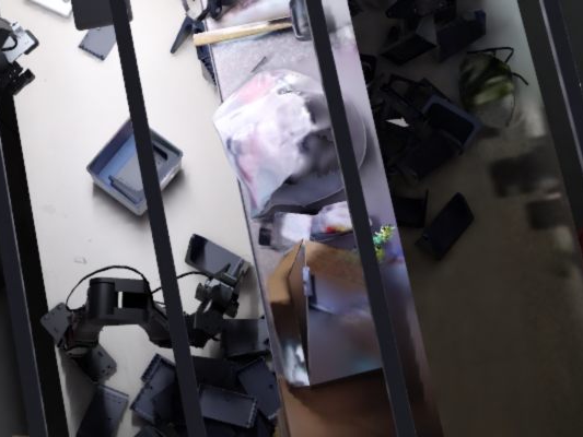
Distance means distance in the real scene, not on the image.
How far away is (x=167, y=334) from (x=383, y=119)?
761 mm

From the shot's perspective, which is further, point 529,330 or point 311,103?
point 529,330

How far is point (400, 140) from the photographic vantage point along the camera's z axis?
462.0 centimetres

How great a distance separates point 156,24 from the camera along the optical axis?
15.429 ft

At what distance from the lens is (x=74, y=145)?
4608 millimetres

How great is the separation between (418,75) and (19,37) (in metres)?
0.99

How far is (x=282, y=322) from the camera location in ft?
13.13

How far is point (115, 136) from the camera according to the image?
452.2 cm

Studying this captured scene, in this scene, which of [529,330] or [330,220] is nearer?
[330,220]

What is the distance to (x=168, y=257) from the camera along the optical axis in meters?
3.22

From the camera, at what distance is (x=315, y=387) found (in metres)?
3.97

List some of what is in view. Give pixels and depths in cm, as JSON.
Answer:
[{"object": "bracket moulding", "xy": [416, 160], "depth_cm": 457.3}, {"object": "blue parts bin", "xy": [116, 154], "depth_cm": 460.0}]

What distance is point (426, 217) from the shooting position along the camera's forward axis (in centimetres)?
456.4

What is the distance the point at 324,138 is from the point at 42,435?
3.802 ft

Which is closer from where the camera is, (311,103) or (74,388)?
(311,103)

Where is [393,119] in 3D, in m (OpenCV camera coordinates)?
(0.241, -0.234, 4.633)

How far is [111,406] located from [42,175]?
58.3 cm

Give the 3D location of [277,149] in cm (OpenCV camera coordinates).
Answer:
(-3.0, -14.4, 406.3)
